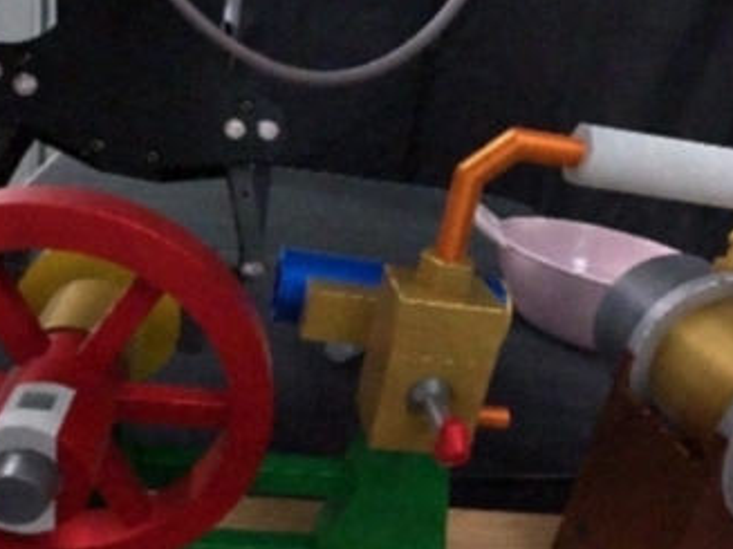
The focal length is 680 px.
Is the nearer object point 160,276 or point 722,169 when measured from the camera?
point 160,276

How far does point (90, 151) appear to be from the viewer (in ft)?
0.635

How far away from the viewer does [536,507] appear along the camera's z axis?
1.051ft

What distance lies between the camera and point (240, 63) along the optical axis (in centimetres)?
82.2

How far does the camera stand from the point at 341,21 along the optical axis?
0.826m

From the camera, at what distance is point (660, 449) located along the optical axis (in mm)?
221

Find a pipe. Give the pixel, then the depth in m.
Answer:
(628, 162), 0.180 m

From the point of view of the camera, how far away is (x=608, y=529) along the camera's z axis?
0.792 ft

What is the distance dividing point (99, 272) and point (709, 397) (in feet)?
0.613

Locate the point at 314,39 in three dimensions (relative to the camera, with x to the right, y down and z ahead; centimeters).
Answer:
(-6.6, -28.7, 82.9)

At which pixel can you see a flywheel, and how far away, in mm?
(68, 395), 139 mm

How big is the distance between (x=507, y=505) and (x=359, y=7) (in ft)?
2.195

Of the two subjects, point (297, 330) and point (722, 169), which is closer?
point (722, 169)

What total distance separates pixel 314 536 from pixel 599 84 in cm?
81.9

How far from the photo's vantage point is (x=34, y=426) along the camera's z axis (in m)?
0.126

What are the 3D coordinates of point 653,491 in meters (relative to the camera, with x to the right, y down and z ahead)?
(0.090, 0.069, 0.221)

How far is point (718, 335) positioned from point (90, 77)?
0.209 m

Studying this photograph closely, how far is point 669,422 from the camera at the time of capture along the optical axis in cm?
25.3
